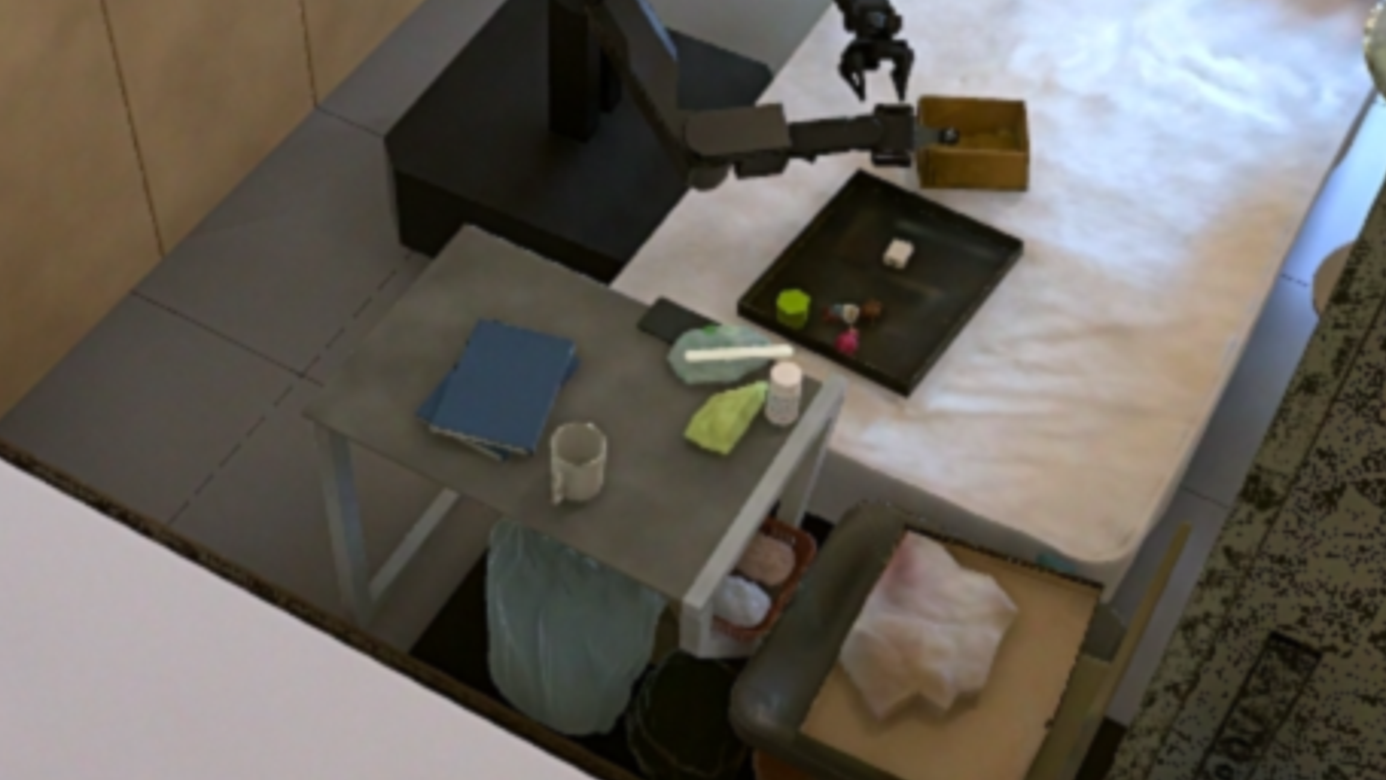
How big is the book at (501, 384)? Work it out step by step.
Real size ≈ 15.1 cm
Endpoints: (457, 367), (551, 404)
Size in the image = sqrt((551 - 457)^2 + (404 - 367)^2) = 101 px
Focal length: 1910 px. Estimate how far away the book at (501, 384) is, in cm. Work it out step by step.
Depth = focal length * real size / size in the image = 1910 * 15.1 / 101 = 285.6 cm
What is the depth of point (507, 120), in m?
3.63
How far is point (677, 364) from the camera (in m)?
2.77
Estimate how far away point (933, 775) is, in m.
2.58
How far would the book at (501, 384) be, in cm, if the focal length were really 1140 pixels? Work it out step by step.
Depth = focal length * real size / size in the image = 1140 * 15.1 / 101 = 170.4 cm
